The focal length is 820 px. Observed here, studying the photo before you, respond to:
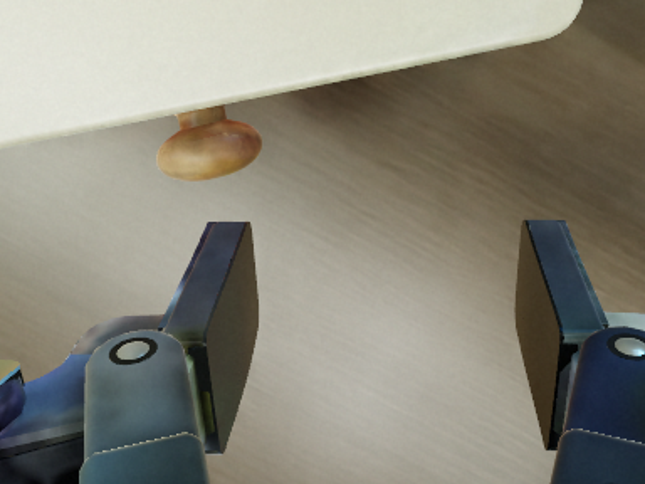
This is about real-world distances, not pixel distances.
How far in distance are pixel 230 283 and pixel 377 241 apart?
0.119 metres

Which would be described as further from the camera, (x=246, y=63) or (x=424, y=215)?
(x=424, y=215)

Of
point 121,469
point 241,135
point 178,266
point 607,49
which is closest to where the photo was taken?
point 121,469

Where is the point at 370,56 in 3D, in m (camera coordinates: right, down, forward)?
(0.007, -0.028, 0.121)

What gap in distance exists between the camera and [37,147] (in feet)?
0.806

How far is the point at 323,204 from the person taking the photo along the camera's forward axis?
0.241 metres

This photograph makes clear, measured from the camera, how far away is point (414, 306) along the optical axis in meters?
0.245

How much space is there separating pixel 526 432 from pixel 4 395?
0.612 ft

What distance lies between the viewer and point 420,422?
253 mm

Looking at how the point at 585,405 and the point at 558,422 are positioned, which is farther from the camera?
the point at 558,422

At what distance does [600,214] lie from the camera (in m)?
0.233

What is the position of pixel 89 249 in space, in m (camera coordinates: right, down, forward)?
(-0.069, 0.002, 0.251)

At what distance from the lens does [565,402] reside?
112 mm

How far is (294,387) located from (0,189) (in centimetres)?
10.5

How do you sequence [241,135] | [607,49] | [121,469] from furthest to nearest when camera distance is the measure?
[607,49], [241,135], [121,469]

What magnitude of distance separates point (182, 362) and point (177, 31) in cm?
5.1

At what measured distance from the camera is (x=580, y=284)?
0.117m

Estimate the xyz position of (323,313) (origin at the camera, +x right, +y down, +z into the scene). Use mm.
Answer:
(0, 21, 248)

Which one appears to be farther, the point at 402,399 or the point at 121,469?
the point at 402,399

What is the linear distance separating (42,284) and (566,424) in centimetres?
20.1

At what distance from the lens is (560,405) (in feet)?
0.369

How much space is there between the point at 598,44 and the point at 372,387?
0.121 metres

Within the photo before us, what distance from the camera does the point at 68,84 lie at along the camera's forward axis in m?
0.128
